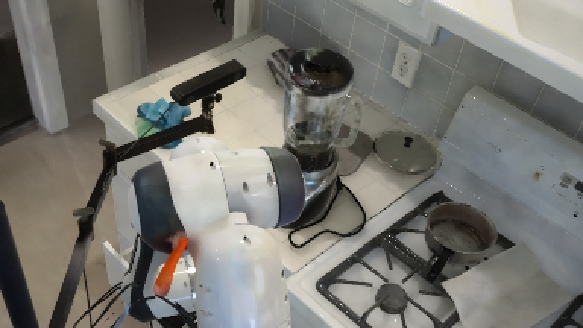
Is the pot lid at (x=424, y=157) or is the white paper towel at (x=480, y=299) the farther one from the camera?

the pot lid

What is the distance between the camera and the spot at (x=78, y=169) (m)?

~2.86 metres

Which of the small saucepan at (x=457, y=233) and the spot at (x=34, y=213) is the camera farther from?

the spot at (x=34, y=213)

